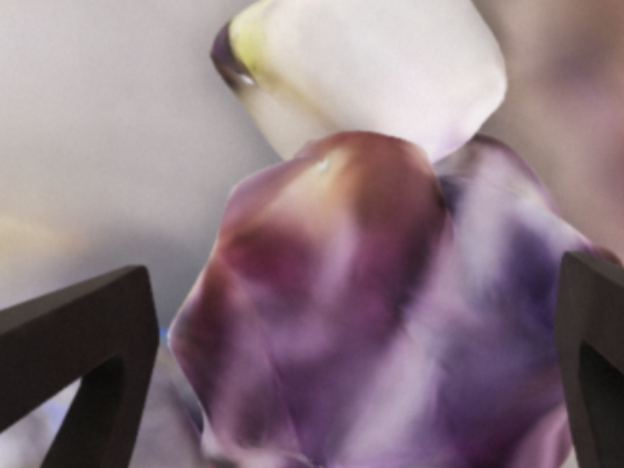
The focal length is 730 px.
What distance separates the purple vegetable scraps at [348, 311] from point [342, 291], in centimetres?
0.4 centimeters.
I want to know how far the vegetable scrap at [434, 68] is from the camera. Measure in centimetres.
12.0 centimeters.
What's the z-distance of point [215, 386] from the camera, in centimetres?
12.5 centimeters.
